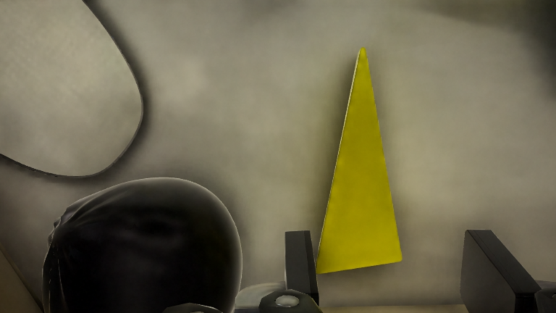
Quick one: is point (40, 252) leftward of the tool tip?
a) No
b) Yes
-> b
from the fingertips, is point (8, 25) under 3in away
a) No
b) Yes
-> a
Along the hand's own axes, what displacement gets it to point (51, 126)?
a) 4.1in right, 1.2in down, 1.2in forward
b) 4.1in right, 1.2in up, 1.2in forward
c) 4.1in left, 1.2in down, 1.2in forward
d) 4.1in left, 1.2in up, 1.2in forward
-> d
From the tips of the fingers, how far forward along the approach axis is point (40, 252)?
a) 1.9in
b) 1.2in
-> b
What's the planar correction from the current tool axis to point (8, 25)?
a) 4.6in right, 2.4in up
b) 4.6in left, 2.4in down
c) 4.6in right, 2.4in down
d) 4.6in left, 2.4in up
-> d
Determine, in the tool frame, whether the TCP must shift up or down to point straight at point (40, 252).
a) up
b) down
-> b
